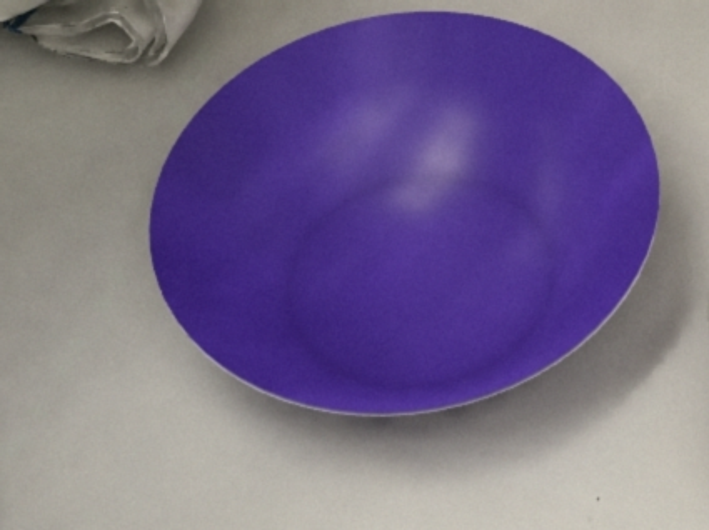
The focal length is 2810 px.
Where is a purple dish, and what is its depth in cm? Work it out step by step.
Location: (516, 230)
Edge pixels: (151, 264), (656, 163)
Apparent size = √((656 - 151)² + (264 - 163)²) = 515 px
Real size ≈ 20.1 cm
Depth = focal length × real size / apparent size = 2810 × 20.1 / 515 = 109.7 cm
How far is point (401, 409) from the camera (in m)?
1.041
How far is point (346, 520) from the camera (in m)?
1.074
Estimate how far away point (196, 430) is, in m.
1.105
